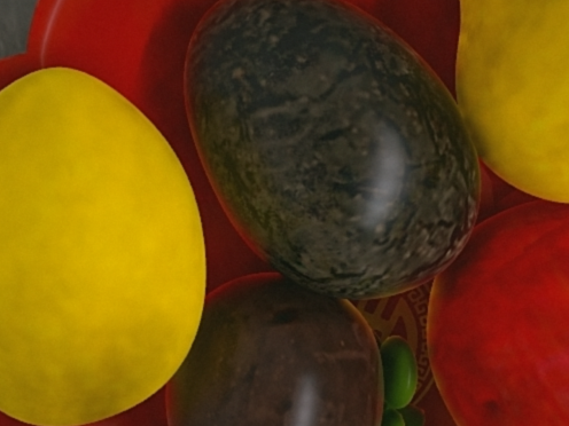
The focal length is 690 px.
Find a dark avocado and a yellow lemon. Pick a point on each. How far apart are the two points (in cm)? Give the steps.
Dark avocado: at (388, 166), depth ~ 14.2 cm
Yellow lemon: at (44, 310), depth ~ 13.3 cm
Offset in the image plane ~ 7.4 cm
Depth offset = 14.2 - 13.3 = 0.9 cm
Straight-line distance = sqrt(offset in the image plane**2 + depth offset**2) = sqrt(7.4**2 + 0.9**2) = 7.5 cm
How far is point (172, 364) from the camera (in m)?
0.159
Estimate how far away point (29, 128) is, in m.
0.132
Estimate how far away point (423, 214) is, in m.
0.147
